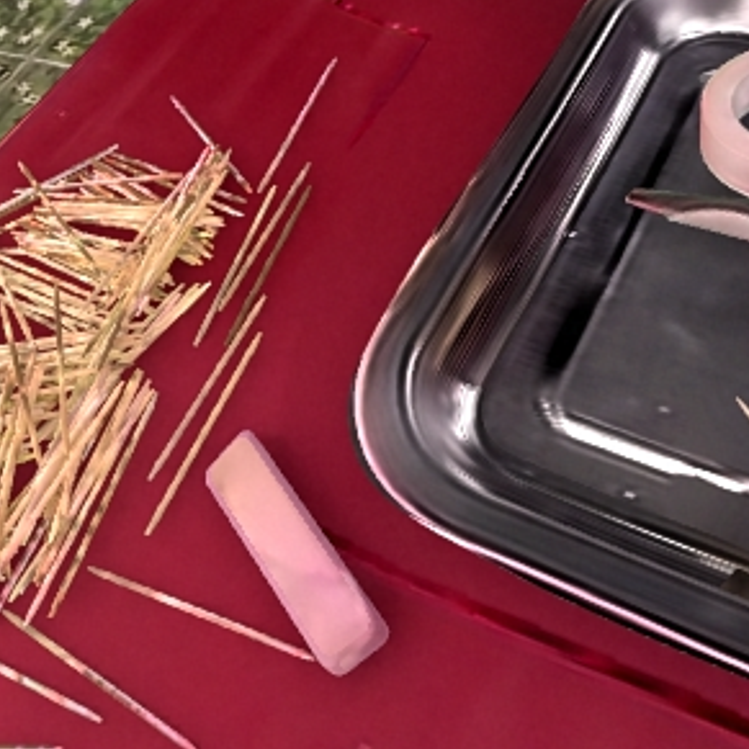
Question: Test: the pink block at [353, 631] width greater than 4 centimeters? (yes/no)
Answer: no

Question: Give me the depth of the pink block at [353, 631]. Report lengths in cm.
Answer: Close to 19.2 centimeters.

